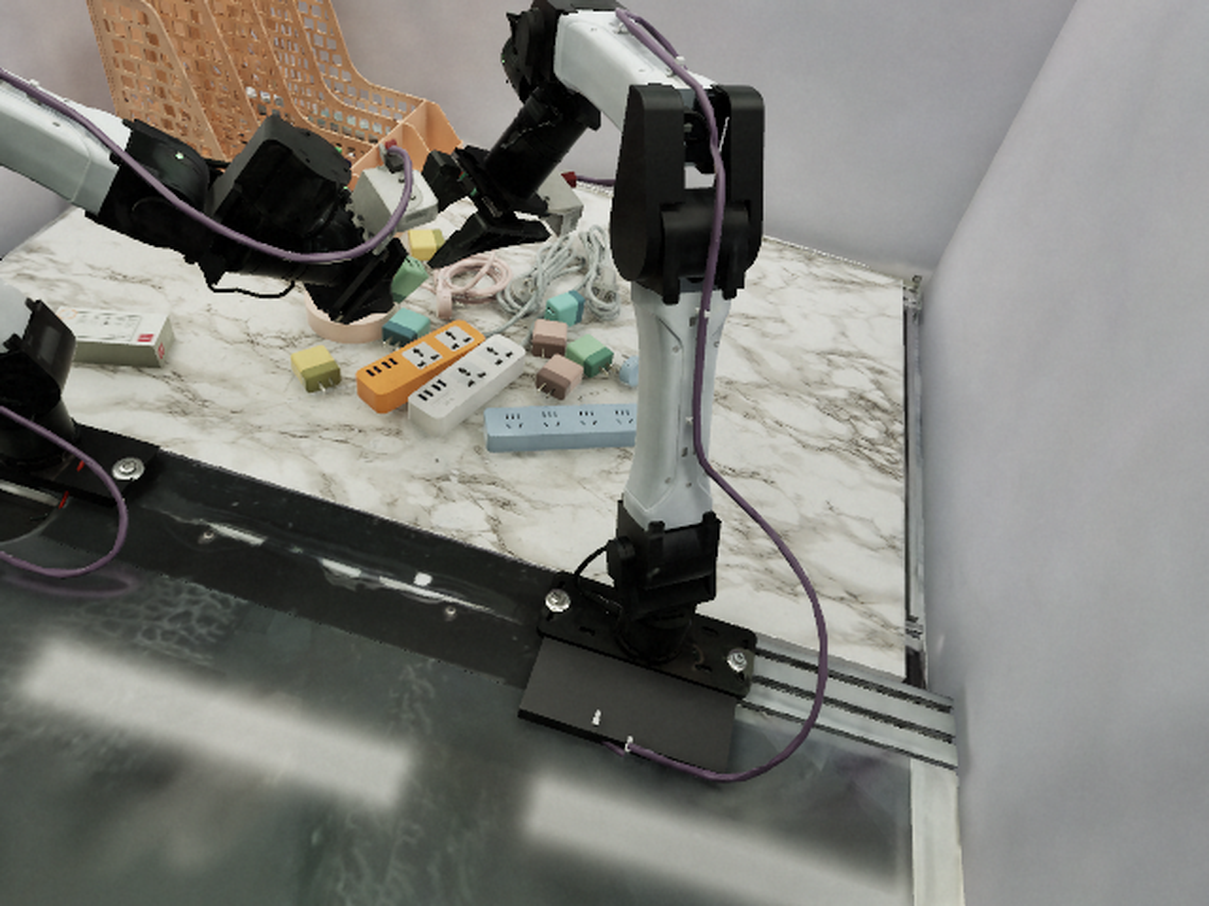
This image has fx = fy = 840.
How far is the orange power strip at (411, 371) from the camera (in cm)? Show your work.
True span ≈ 16.4 cm
Endpoints: (359, 398), (483, 336)
Span in pixels = sqrt((483 - 359)^2 + (398 - 336)^2) = 139 px
Distance = focal length * true span / span in pixels = 840 * 16.4 / 139 = 99.1 cm
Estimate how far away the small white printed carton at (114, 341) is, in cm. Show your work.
True span ≈ 6.1 cm
Endpoints: (113, 365), (117, 311)
Span in pixels = sqrt((117 - 113)^2 + (365 - 311)^2) = 54 px
Distance = focal length * true span / span in pixels = 840 * 6.1 / 54 = 94.9 cm
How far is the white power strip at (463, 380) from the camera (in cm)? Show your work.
True span ≈ 5.7 cm
Endpoints: (451, 365), (482, 405)
Span in pixels = sqrt((482 - 451)^2 + (405 - 365)^2) = 51 px
Distance = focal length * true span / span in pixels = 840 * 5.7 / 51 = 93.9 cm
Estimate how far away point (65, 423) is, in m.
0.789
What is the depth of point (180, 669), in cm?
70.5
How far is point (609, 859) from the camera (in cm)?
65.9
